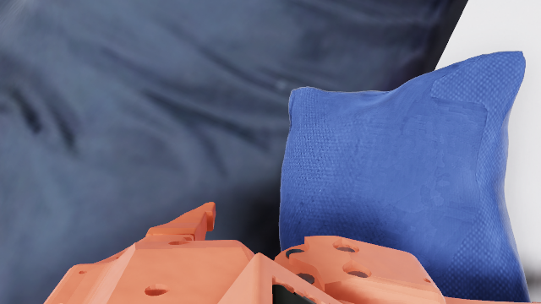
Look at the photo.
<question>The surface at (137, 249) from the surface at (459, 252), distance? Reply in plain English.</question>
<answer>Close to 0.097 m.</answer>
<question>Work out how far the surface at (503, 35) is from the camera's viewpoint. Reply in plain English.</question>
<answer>Maybe 0.182 m.</answer>
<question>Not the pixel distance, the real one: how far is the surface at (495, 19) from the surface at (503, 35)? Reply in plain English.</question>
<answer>About 0.007 m.</answer>
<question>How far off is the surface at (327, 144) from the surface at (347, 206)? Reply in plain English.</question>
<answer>About 0.025 m, straight-line.</answer>
